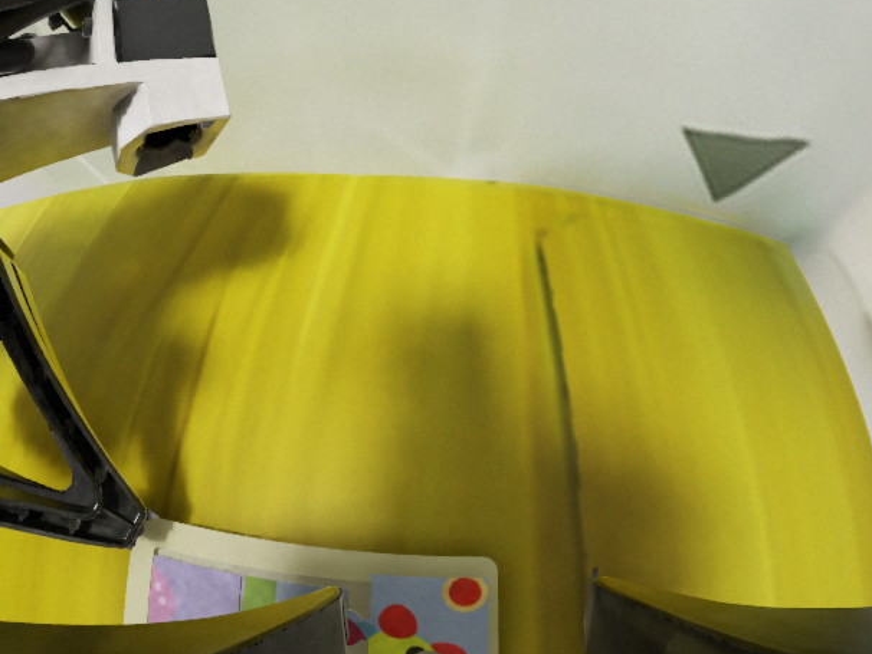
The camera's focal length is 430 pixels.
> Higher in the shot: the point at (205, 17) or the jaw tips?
In the shot, the point at (205, 17) appears higher than the jaw tips.
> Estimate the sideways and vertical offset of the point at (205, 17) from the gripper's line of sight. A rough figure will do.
In its own frame, the gripper should go toward the point at (205, 17) by 3 inches to the left and 6 inches up.
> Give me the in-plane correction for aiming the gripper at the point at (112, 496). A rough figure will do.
For the TCP to aim directly at the point at (112, 496), the required in-plane correction is 3 inches to the left and 1 inch up.
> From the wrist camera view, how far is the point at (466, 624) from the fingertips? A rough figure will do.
From the end effector fingertips to the point at (466, 624) it is 1 inch.
